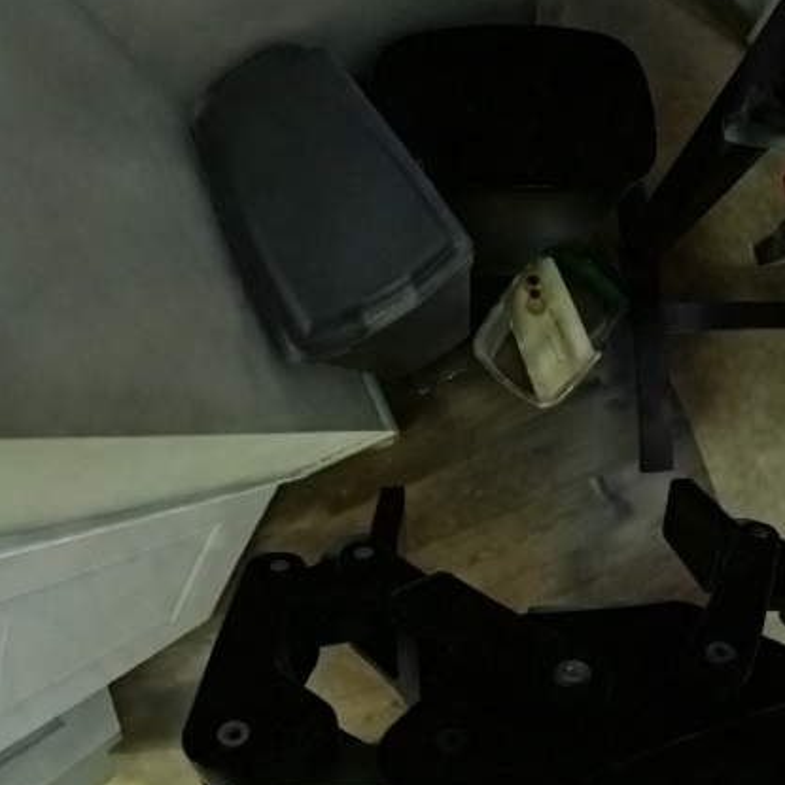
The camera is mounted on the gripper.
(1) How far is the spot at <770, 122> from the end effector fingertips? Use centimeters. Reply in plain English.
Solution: Straight-line range from the fingertips to the spot at <770, 122>: 30.3 cm.
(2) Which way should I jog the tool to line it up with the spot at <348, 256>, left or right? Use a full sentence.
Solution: To grasp the spot at <348, 256>, the jaws have to slide left.
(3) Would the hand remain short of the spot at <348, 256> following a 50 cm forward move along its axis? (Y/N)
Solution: N
